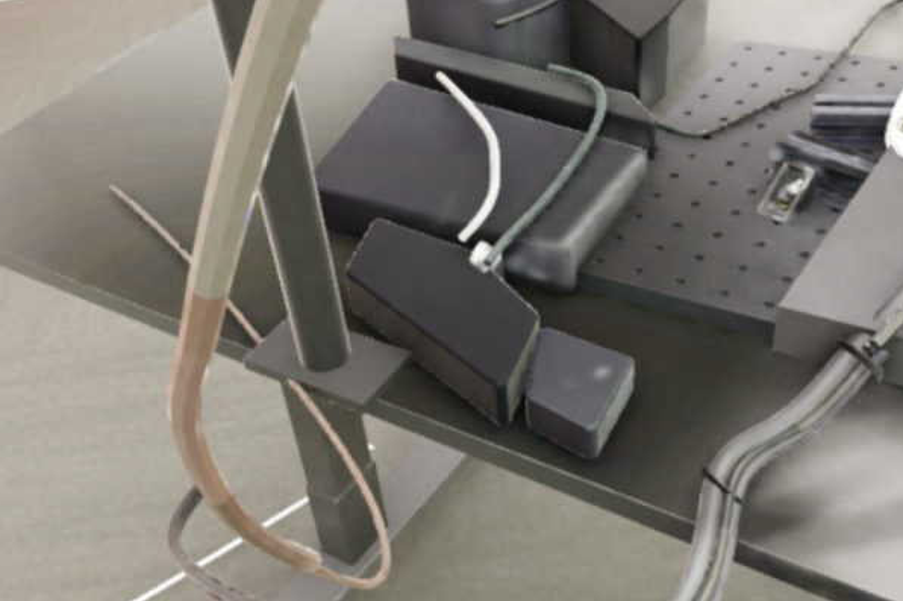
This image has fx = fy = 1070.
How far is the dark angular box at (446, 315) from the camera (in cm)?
62.3
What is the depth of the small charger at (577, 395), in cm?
55.2
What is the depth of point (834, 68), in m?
0.750
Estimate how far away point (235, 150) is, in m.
0.081
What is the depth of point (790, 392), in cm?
55.2
